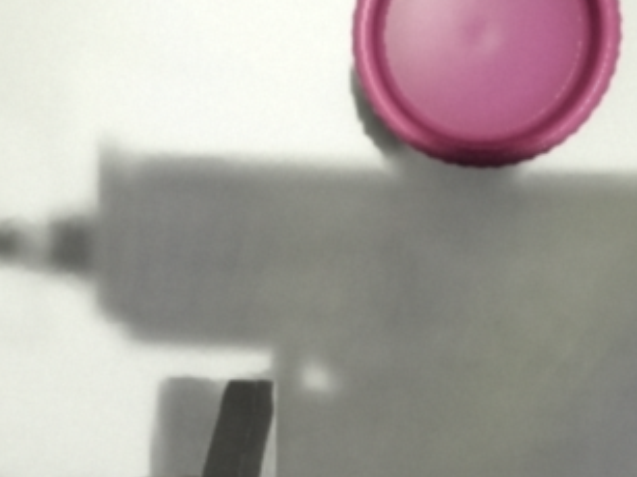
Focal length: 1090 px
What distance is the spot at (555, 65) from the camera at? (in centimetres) Close to 21.6 centimetres.
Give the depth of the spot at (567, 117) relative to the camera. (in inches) It's about 8.3 inches away.
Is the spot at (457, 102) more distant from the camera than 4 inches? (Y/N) Y
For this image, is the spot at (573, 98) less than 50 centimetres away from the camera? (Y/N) Y
